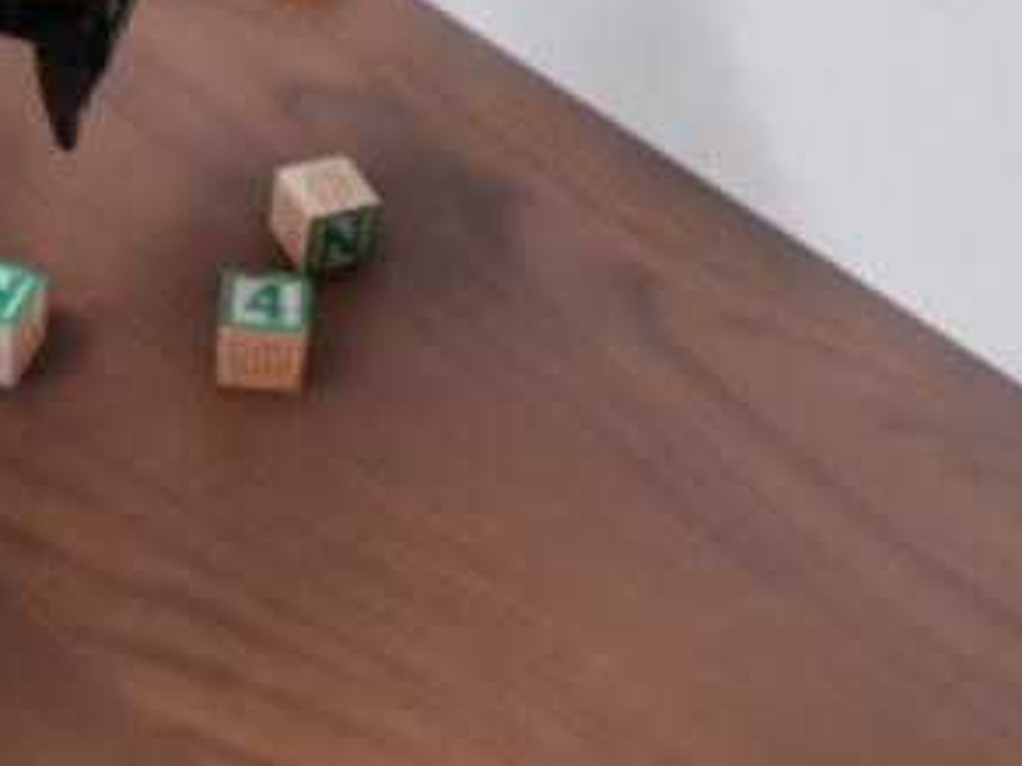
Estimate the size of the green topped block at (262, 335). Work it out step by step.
Actual size ≈ 4.1 cm
Opposite edges: (258, 387), (268, 273)
Apparent size = √((268 - 258)² + (387 - 273)²) = 114 px
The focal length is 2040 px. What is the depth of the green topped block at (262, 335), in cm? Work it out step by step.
Depth = focal length · actual size / apparent size = 2040 · 4.1 / 114 = 73.4 cm
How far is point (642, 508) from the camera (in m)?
0.722
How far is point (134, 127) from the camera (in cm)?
81.9
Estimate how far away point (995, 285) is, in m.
0.795
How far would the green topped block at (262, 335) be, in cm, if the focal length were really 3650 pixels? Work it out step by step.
Depth = focal length · actual size / apparent size = 3650 · 4.1 / 114 = 131.3 cm
